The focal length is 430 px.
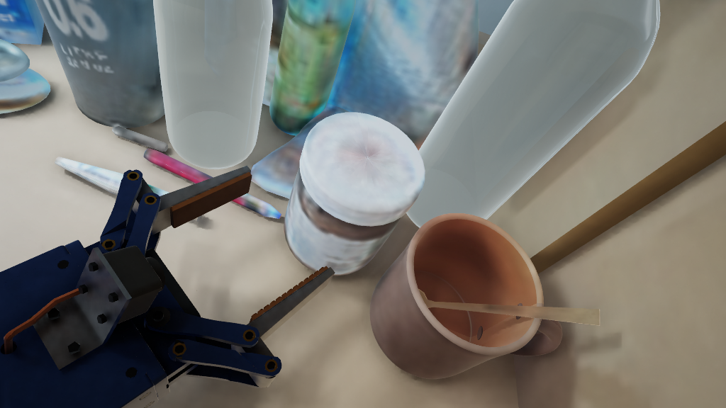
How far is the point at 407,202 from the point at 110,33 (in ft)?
0.744

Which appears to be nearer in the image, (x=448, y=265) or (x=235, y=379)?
(x=235, y=379)

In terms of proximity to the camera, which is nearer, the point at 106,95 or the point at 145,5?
the point at 145,5

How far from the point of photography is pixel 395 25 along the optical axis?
1.080ft

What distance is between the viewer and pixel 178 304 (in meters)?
0.213

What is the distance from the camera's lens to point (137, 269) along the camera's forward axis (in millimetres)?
181

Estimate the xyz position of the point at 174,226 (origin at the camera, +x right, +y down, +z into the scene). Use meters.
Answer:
(-0.112, 0.013, 0.253)

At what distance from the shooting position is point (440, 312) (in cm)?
34.7

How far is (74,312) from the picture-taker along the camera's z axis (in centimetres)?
18.7

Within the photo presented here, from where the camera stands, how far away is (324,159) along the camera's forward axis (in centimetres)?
26.6

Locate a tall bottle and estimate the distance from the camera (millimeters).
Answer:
[215, 91], 288 millimeters

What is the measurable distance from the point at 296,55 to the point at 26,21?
0.775 ft

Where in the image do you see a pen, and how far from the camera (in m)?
(151,156), 0.343 m

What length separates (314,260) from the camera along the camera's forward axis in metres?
0.317

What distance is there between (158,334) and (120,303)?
39 millimetres

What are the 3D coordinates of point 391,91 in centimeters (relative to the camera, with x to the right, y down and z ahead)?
(2.5, -9.9, 37.5)

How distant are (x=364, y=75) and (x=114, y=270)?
0.859 ft

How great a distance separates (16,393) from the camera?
16.7 centimetres

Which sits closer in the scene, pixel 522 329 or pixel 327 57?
pixel 522 329

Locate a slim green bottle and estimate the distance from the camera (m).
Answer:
(309, 55), 0.331 m
